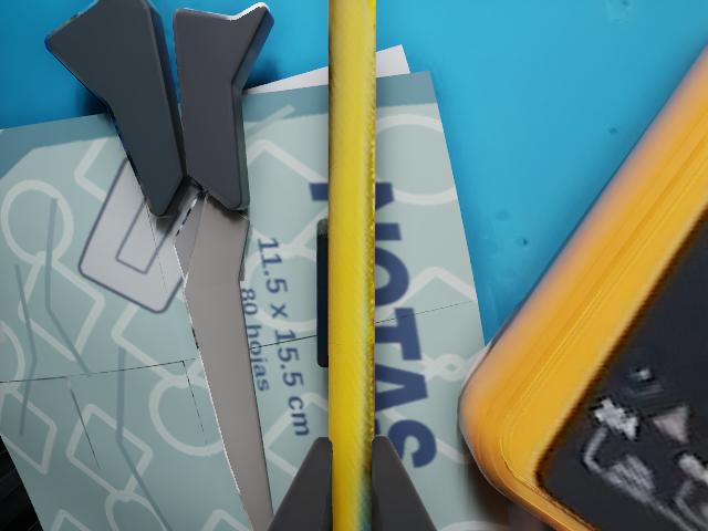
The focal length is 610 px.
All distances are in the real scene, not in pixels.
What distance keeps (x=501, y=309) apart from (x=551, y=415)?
0.114 ft

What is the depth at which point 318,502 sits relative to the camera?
0.089m

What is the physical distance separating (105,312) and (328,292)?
5.7 centimetres

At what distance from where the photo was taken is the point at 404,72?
13.1 centimetres

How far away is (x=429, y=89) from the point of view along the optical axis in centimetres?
12.9

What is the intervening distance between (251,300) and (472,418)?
0.170 feet

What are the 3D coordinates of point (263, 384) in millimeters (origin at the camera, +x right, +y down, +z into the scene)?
(-20, 26, 133)

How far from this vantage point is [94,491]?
157 mm

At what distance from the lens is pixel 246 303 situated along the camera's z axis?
131 millimetres

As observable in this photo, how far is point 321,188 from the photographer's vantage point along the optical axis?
0.128 meters

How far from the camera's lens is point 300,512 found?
87 mm

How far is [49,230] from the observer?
13.8 centimetres

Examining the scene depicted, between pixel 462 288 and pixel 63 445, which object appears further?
pixel 63 445

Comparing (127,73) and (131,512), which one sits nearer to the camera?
(127,73)

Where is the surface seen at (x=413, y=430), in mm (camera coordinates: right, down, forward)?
(13, 36, 132)

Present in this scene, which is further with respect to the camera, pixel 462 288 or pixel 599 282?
pixel 462 288
